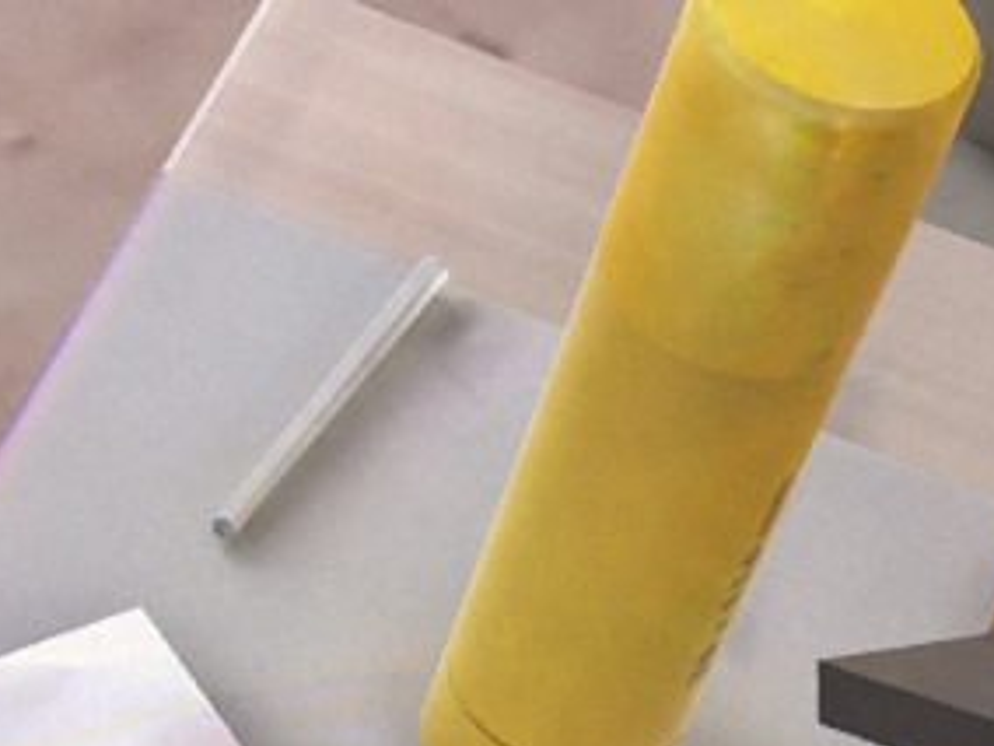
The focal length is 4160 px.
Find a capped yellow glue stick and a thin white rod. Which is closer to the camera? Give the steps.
Capped yellow glue stick: pixel (649, 579), depth ≈ 45.0 cm
Thin white rod: pixel (407, 309), depth ≈ 53.6 cm
Depths: 45.0 < 53.6
Closer: capped yellow glue stick
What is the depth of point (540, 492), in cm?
45.3
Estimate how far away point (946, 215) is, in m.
0.92
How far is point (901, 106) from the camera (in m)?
0.40
